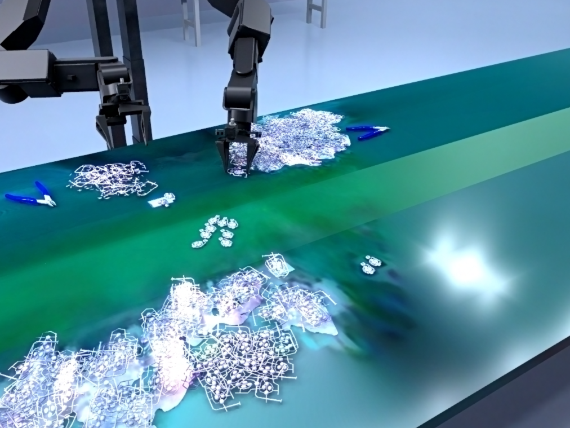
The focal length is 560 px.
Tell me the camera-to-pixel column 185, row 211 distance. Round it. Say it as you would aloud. One hundred twenty centimetres
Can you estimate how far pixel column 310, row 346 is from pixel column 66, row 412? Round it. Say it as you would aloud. Thirty-six centimetres
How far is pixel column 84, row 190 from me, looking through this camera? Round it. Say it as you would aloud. One hundred twenty-seven centimetres
